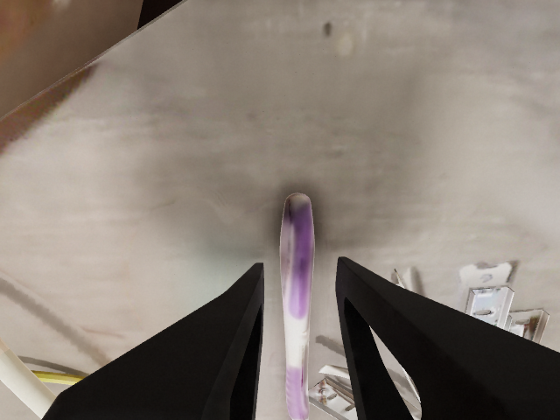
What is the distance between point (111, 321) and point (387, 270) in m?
0.125

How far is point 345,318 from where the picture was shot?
0.096 meters

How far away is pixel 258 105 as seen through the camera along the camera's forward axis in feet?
0.333

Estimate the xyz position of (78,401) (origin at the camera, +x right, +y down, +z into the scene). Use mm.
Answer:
(-24, 23, 37)

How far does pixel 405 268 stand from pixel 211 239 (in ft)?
0.265

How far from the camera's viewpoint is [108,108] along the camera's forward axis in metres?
0.102

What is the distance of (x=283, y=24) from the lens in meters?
0.092

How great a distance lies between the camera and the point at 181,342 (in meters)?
0.051

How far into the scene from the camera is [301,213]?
10.7 cm

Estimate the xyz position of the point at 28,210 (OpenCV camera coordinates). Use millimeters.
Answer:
(-95, 0, 117)

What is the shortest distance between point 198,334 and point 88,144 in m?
0.086

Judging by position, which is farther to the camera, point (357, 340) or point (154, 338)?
point (357, 340)

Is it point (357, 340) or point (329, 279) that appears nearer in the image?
point (357, 340)

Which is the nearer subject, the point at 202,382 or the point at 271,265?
the point at 202,382

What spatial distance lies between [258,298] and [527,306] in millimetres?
128

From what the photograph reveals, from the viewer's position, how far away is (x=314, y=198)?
0.379ft

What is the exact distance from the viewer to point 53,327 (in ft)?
0.467

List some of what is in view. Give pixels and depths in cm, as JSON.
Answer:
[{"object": "white purple toothbrush", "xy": [302, 270], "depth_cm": 11.3}]
